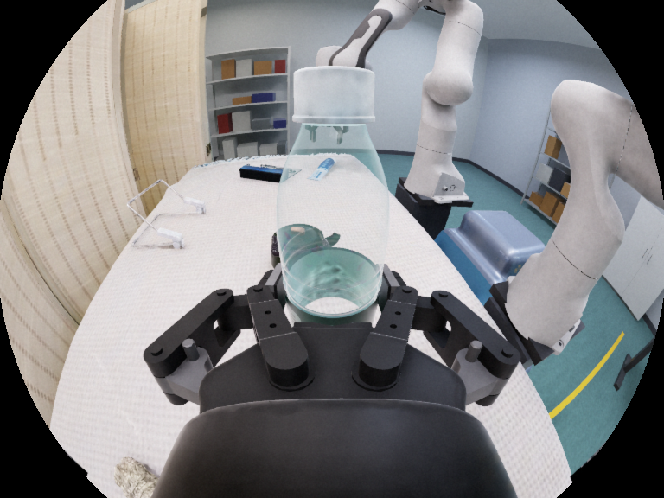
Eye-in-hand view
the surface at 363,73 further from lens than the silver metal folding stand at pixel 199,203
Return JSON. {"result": false}
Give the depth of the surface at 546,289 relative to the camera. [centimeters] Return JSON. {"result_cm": 23.1}
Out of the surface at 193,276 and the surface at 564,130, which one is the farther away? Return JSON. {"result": "surface at 193,276"}
